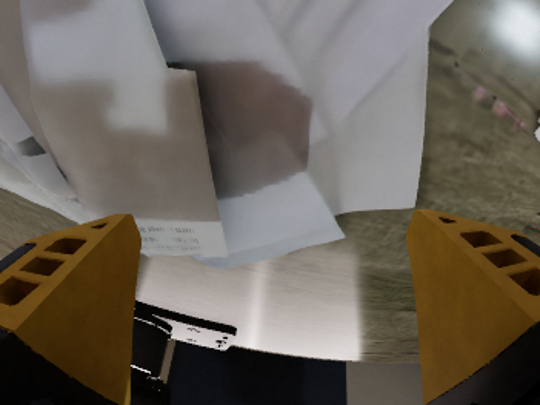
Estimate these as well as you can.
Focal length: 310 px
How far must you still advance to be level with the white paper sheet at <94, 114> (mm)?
20 mm
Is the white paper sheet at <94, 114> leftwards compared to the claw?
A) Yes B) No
A
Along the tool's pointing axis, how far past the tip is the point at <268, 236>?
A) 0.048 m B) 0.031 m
A
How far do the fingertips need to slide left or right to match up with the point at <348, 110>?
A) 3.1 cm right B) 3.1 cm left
A
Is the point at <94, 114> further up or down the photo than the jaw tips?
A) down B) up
B
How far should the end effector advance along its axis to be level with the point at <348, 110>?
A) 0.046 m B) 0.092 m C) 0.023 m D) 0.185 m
A
